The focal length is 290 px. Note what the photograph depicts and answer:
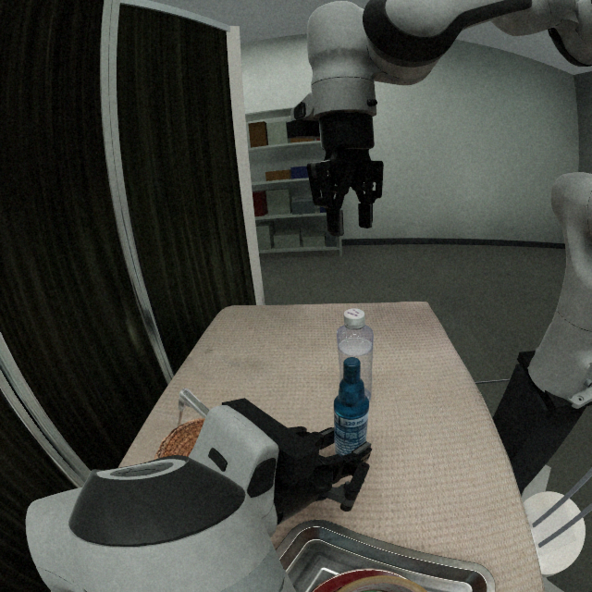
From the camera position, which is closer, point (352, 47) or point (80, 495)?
point (80, 495)

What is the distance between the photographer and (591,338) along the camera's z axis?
0.987 feet

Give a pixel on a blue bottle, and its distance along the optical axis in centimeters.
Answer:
[344,419], 29.4 centimeters

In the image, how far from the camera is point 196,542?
68 mm

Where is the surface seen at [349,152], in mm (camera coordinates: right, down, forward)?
(72, -194, 354)

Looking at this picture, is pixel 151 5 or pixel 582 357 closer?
pixel 582 357

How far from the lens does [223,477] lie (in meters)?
0.11

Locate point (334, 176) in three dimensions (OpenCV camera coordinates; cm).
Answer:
(5.2, -16.2, 36.7)

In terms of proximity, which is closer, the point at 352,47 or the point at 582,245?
the point at 352,47

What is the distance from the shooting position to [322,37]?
0.27m

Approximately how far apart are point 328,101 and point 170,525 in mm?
409

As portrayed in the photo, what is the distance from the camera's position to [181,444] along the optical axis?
29.6 centimetres

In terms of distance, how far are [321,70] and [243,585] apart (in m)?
0.46

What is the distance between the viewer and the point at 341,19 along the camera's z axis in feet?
0.81

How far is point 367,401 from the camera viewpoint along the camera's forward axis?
0.30m

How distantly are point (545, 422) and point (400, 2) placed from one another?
0.68m

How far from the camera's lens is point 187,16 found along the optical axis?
2.002 feet

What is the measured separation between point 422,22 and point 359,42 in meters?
0.12
